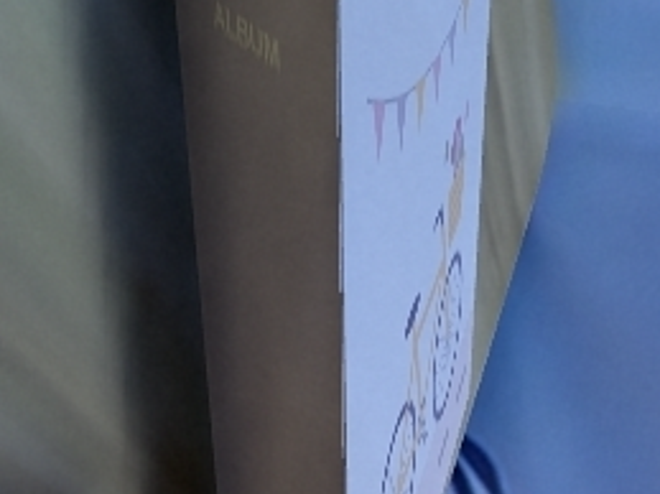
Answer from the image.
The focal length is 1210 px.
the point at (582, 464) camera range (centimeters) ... 42.3
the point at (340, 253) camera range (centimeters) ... 15.0
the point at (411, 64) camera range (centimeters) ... 18.2
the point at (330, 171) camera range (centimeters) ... 14.6
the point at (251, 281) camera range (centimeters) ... 18.0
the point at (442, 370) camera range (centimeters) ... 25.7
